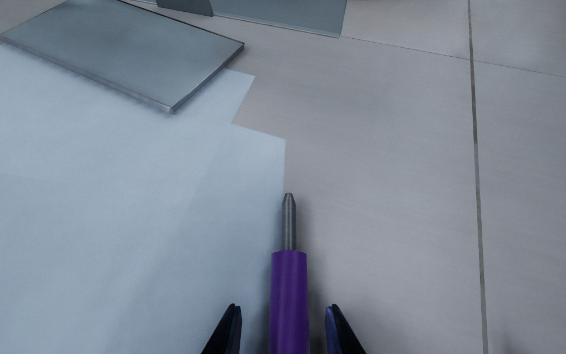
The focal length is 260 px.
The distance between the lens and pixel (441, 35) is 21.2 centimeters.
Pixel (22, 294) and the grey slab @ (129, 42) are 18.1 centimeters apart.
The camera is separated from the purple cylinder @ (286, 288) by 9.9 centimeters.
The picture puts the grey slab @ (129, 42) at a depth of 20.2 centimeters.
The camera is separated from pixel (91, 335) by 10.4 centimeters.
